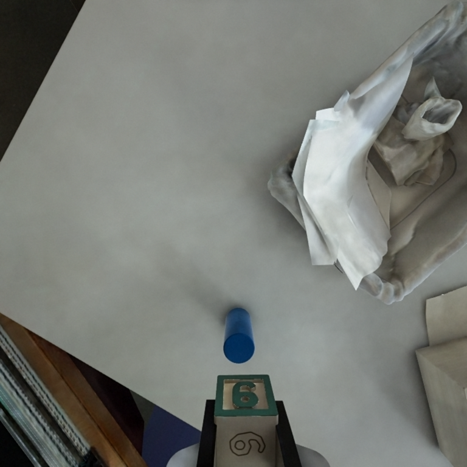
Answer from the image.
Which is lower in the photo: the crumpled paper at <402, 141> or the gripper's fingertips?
the gripper's fingertips

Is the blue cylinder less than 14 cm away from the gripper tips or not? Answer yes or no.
yes

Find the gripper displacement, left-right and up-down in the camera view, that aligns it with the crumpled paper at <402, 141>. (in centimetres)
14.9 cm right; 17.6 cm up

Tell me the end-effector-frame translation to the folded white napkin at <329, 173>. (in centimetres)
6.6 cm right; 13.9 cm up; 6.4 cm forward

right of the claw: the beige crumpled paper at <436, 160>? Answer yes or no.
yes

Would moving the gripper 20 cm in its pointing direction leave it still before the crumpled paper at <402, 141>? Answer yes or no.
no

